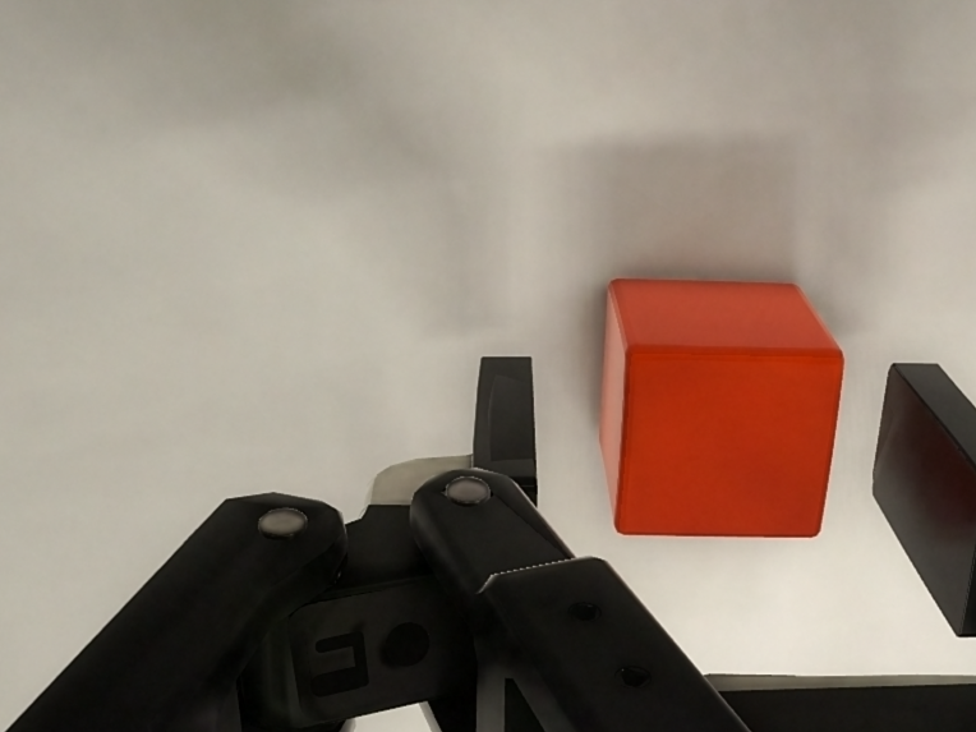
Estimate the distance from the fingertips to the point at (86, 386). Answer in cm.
Something like 9.5 cm.
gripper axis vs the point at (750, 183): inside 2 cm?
no
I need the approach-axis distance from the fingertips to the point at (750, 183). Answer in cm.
Around 1.8 cm forward.
